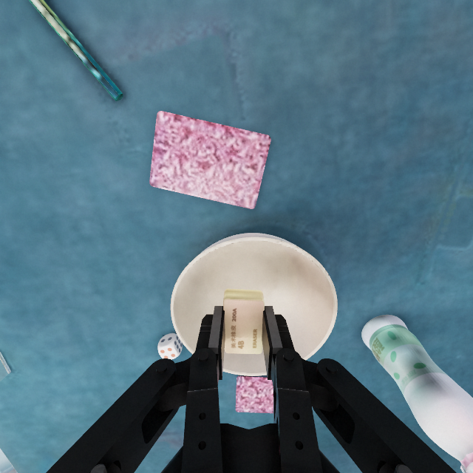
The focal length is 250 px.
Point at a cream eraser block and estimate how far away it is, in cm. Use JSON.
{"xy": [238, 313], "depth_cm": 15.1}
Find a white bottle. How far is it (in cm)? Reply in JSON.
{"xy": [451, 414], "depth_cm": 15.3}
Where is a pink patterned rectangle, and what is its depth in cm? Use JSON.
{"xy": [213, 177], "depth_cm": 19.2}
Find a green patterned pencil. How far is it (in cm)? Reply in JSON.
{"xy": [61, 30], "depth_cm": 15.6}
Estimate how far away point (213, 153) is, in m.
0.186
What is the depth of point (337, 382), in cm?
10.4
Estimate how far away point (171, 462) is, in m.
0.080
